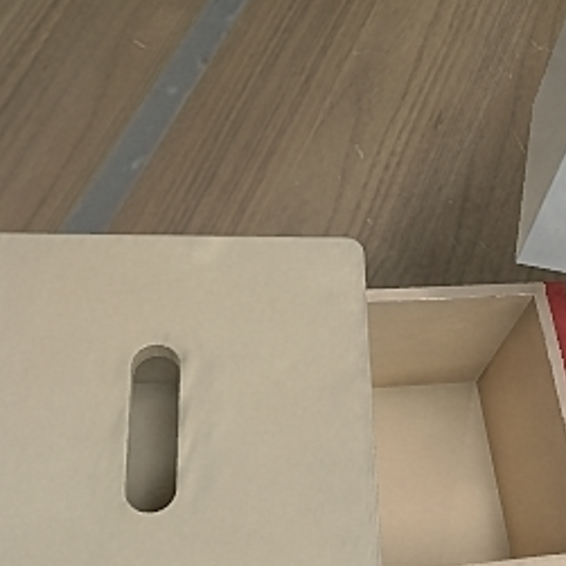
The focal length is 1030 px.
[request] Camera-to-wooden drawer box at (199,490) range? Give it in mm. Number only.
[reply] 339
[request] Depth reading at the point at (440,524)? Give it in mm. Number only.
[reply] 439
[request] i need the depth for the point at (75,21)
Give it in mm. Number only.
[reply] 579
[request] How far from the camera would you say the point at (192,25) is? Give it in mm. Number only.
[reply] 581
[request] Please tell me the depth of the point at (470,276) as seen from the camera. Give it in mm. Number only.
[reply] 512
